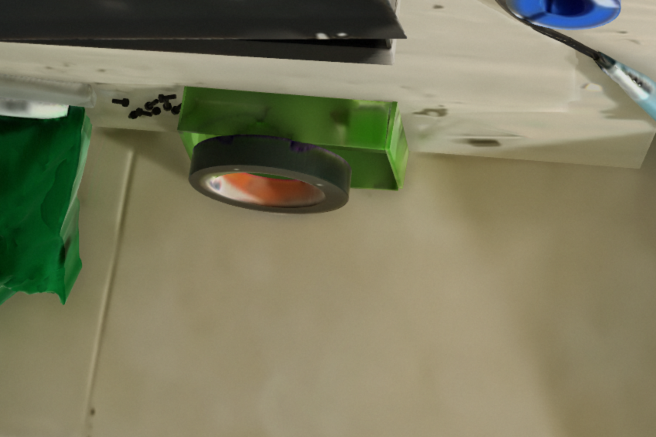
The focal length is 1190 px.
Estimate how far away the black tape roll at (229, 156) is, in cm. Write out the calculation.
Physical span ≈ 10.4 cm
Edge pixels: (190, 164), (350, 184)
Span in the image = √((350 − 190)² + (184 − 164)²) = 161 px
Distance from the camera = focal length × physical span / span in the image = 1190 × 10.4 / 161 = 76.9 cm
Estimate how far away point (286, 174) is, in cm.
75.0
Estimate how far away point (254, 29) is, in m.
0.551
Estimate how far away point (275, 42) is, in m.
0.569
